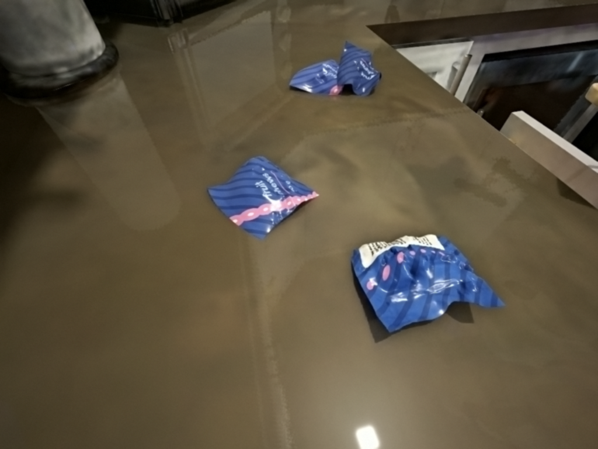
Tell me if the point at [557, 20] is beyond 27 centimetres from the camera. yes
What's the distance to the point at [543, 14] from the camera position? It's about 58.9 centimetres away.
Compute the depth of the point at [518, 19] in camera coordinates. I'd estimate 58.4 centimetres.
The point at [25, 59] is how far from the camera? 34.3 centimetres, roughly.
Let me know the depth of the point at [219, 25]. 53.0 centimetres or so.
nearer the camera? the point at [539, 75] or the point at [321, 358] The point at [321, 358], I think.
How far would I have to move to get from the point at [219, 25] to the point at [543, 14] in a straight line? I get 68.7 centimetres.
